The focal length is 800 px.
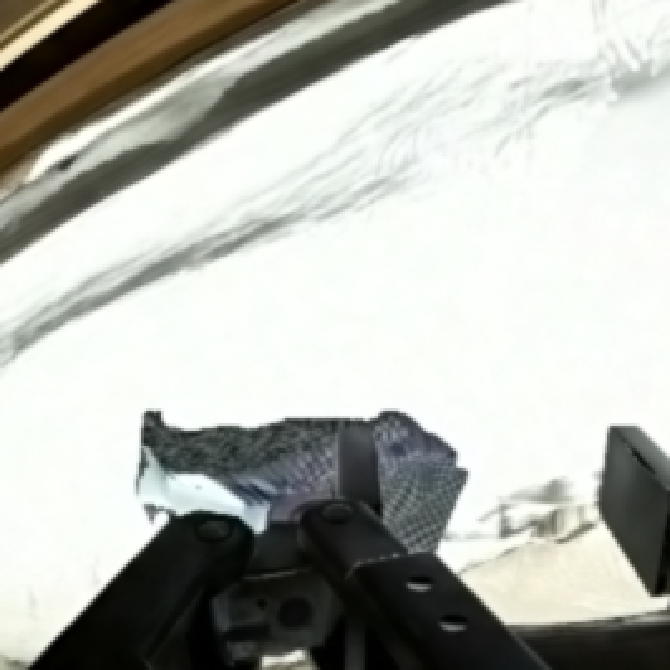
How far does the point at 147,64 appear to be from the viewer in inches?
23.63

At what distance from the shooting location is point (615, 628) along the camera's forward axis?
92 mm

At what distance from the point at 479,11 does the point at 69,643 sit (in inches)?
15.04

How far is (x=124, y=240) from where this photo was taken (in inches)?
20.22

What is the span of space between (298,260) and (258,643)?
34.4 centimetres

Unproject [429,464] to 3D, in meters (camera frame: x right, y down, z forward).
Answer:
(0.068, 0.094, 0.570)

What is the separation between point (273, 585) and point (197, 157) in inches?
15.54

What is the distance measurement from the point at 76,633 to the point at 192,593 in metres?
0.02

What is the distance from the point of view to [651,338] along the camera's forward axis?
0.46m

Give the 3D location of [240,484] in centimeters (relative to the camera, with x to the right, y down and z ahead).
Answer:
(-5.9, 9.4, 49.4)

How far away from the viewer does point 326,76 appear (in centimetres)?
43.5

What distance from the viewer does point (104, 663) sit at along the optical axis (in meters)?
0.08

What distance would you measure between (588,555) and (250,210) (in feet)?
1.44

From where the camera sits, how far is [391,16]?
1.546 feet

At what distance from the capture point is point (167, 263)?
1.605ft

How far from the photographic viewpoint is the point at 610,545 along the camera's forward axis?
25.58 inches

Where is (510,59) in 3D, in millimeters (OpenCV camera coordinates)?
(91, -143, 393)
